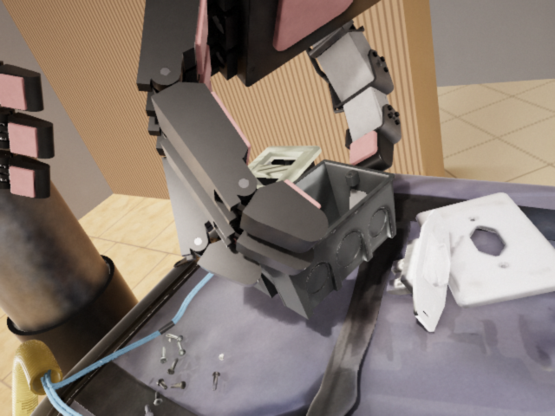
hey which is further back, the white socket module seen at [431, 269] or the spot at pixel [190, 77]
white socket module seen at [431, 269]
Does the spot at pixel [415, 202] or the spot at pixel [379, 317] sit farther from the camera?
spot at pixel [415, 202]
Where along the depth axis is the white outlet cover plate seen at [512, 269], counting from the camera? (Unit: centimetres) Number only.
31.7
what is distance of the yellow corrugated conduit seen at [35, 354] to the camera
(Unit: centimetres) Number only.
36.3
